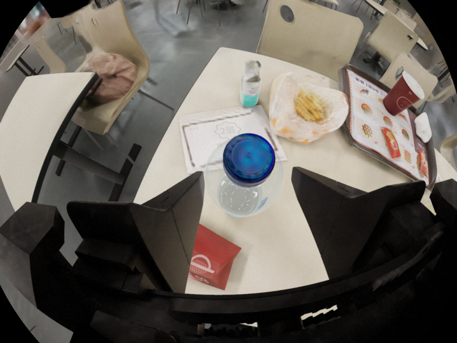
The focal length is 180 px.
the paper bag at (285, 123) target offset from the fingertips (cm; use signs: + is right and down and forward) = (+9.2, +0.0, +20.6)
the dark tray at (345, 88) sideways correction (cm; use signs: + is right) = +29.2
approach-axis distance from the jaw tips to the small bottle at (253, 91) (cm) = 23.0
